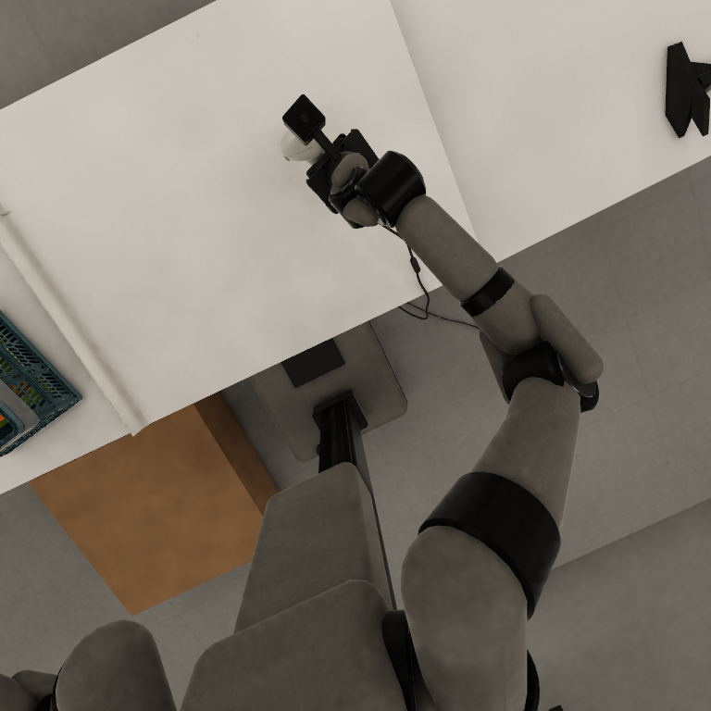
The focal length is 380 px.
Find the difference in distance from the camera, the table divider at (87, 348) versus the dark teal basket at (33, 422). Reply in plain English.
9.9 cm more distance.
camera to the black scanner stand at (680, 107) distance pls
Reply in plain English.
It's 74.0 cm away.
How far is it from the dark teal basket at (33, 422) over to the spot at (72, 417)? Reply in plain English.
Just about 14.4 cm.
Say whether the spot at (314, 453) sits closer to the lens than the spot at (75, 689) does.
No.
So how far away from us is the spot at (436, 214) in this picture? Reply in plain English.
Roughly 41.4 cm from the viewpoint.
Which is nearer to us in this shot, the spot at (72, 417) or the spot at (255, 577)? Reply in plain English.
It's the spot at (255, 577).
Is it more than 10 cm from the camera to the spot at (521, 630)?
Yes.
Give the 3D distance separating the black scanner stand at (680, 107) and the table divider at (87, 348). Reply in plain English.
Looks like 124.1 cm.
